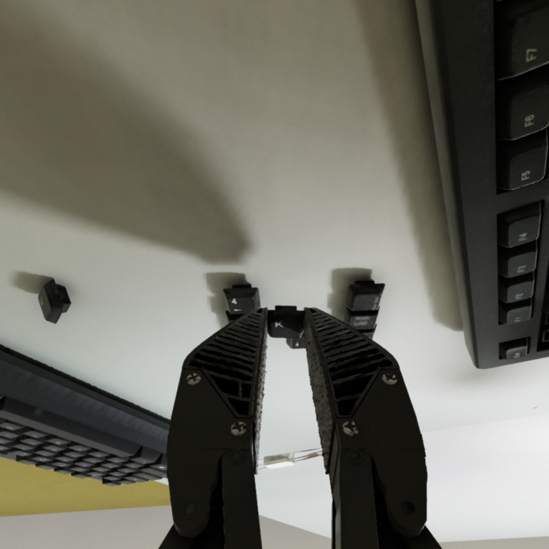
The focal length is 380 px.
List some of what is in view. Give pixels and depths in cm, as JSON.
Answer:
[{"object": "black keycap", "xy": [359, 291], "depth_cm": 18.7}]

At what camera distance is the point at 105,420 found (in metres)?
0.285

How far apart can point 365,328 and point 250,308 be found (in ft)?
0.212

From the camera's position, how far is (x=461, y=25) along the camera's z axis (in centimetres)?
9.0

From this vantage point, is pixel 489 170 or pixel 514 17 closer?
pixel 514 17

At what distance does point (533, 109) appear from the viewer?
0.335 ft

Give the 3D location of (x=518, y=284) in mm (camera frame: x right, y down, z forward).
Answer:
(100, 4, 157)

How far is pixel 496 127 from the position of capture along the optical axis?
0.110 meters

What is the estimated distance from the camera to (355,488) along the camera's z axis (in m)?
0.094

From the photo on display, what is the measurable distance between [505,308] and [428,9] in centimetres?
13.1

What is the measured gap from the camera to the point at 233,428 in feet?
0.350

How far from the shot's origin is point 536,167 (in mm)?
116

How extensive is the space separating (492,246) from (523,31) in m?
0.077

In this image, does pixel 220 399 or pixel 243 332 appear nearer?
pixel 220 399

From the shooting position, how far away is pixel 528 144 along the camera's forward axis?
0.366ft

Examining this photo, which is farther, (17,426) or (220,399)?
(17,426)

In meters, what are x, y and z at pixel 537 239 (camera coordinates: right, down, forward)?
(0.099, -0.013, 0.146)

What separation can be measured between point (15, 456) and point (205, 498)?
1.180ft
